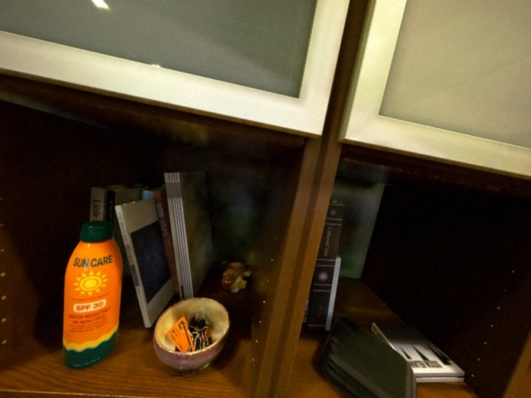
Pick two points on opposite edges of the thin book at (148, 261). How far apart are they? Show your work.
Physical size: about 21.5 cm
Edge pixels: (134, 201), (161, 311)
Size in pixels = sqrt((161 - 134)^2 + (311 - 201)^2) = 113 px
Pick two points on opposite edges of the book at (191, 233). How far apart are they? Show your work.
Physical size: about 26.7 cm
Edge pixels: (184, 172), (198, 290)
Size in pixels = sqrt((198 - 184)^2 + (290 - 172)^2) = 119 px
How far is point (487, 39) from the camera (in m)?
0.185
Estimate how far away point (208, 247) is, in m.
0.527
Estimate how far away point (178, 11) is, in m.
0.160
